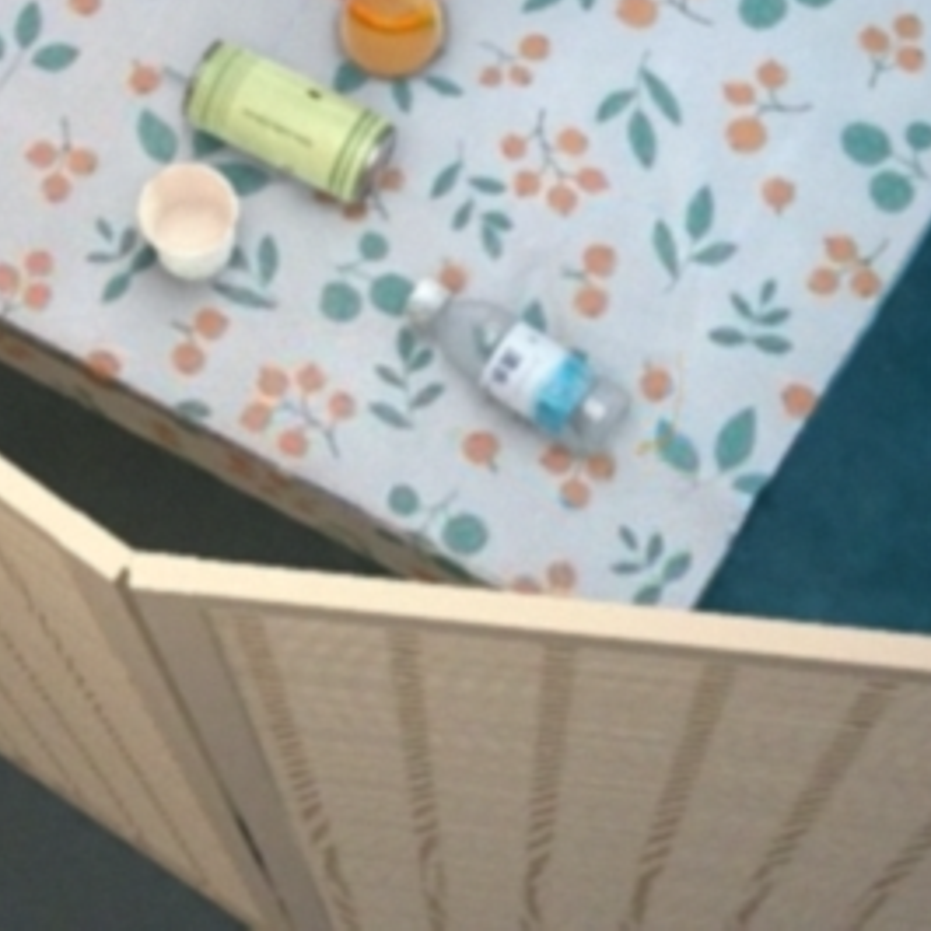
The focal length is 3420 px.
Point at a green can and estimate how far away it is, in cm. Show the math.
Pixel: (271, 99)
Edge pixels: (192, 72), (384, 168)
Size in pixels = sqrt((384 - 192)^2 + (168 - 72)^2) = 215 px
Actual size: about 15.5 cm
Depth = focal length * actual size / size in pixels = 3420 * 15.5 / 215 = 246.6 cm
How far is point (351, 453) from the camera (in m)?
2.401
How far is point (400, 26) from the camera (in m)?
2.445
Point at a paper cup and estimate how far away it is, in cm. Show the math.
Pixel: (173, 204)
Edge pixels: (189, 165), (189, 279)
Size in pixels = 279 - 165 = 114 px
Actual size: about 8.2 cm
Depth = focal length * actual size / size in pixels = 3420 * 8.2 / 114 = 246.0 cm
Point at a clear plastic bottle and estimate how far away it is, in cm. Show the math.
Pixel: (470, 344)
Edge pixels: (437, 311), (615, 430)
Size in pixels = sqrt((615 - 437)^2 + (430 - 311)^2) = 214 px
Actual size: about 15.0 cm
Depth = focal length * actual size / size in pixels = 3420 * 15.0 / 214 = 239.7 cm
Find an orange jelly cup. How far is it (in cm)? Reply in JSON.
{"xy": [390, 1], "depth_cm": 244.7}
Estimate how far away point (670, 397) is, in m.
2.397
